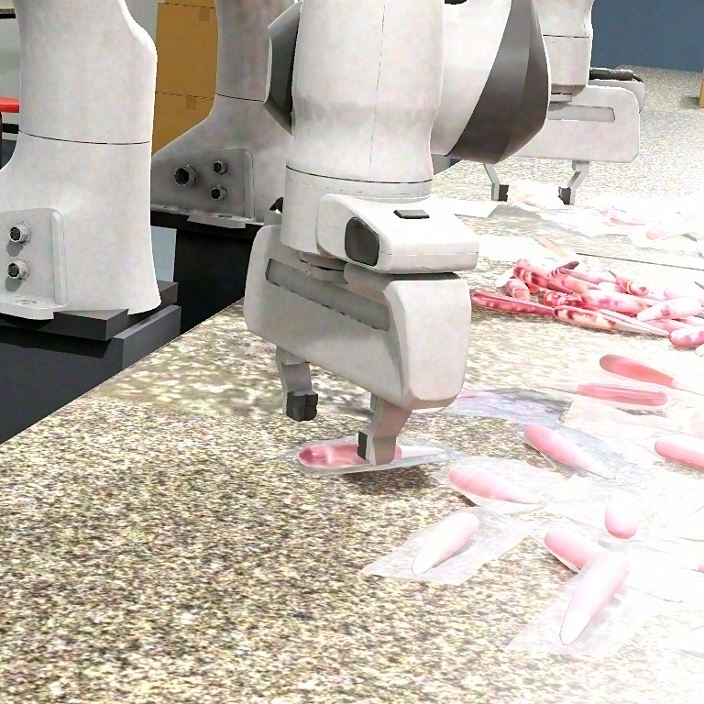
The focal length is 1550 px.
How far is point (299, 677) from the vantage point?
27.18 inches

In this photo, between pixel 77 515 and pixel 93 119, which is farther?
pixel 93 119

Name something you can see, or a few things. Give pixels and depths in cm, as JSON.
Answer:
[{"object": "empty bag", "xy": [517, 410], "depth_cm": 107.5}, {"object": "filled bag", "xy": [603, 390], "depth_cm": 115.2}]

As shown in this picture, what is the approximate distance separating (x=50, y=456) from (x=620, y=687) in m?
0.401

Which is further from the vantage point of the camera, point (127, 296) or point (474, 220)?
point (474, 220)

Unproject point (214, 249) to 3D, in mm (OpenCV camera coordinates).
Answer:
(-157, -117, 1772)

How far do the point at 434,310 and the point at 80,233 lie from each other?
1.577 ft

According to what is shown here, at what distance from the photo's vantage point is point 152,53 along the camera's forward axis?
1.269 meters

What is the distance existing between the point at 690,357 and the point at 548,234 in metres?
0.609

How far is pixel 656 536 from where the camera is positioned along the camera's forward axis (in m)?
0.912

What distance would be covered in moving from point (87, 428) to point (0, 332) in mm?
300

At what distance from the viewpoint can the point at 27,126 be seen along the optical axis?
126.2cm

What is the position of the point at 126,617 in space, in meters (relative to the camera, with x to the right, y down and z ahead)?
(-0.107, 0.126, 0.735)

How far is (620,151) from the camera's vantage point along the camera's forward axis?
154.5cm

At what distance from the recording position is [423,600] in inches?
31.01

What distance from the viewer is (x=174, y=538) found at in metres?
0.838

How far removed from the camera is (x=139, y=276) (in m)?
1.297

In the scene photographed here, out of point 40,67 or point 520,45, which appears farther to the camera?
point 40,67
